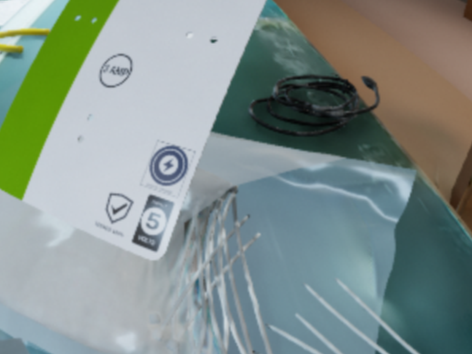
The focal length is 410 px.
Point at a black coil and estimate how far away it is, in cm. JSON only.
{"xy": [310, 108], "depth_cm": 32.0}
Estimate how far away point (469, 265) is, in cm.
23.9
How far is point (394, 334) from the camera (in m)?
0.188
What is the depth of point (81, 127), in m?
0.145
